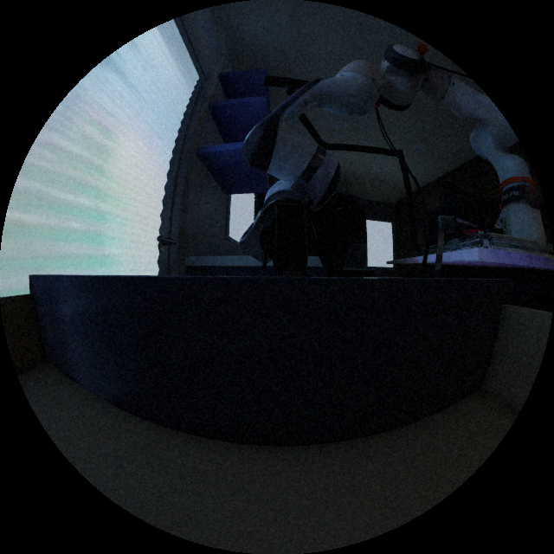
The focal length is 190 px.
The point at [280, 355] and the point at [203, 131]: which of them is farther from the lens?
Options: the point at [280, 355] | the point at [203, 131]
the point at [203, 131]
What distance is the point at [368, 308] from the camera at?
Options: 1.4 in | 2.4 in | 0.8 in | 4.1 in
4.1 in
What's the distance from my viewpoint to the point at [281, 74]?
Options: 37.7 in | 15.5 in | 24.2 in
37.7 in
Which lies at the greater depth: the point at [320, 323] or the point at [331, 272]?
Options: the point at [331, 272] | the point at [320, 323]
the point at [331, 272]
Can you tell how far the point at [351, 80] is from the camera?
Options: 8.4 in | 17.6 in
8.4 in
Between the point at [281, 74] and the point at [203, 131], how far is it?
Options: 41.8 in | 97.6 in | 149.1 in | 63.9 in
41.8 in
